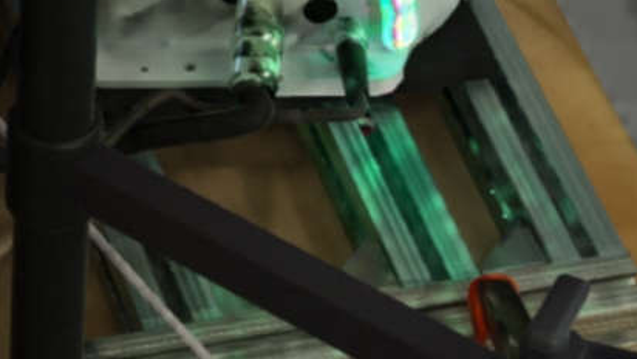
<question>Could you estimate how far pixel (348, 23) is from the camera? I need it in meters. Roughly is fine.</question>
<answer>1.9</answer>
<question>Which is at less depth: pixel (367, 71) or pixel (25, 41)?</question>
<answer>pixel (25, 41)</answer>
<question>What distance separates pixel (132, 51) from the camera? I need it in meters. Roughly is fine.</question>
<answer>1.9</answer>
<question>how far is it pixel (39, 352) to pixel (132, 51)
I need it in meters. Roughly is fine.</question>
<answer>0.3</answer>
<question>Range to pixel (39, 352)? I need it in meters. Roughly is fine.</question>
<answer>1.7</answer>
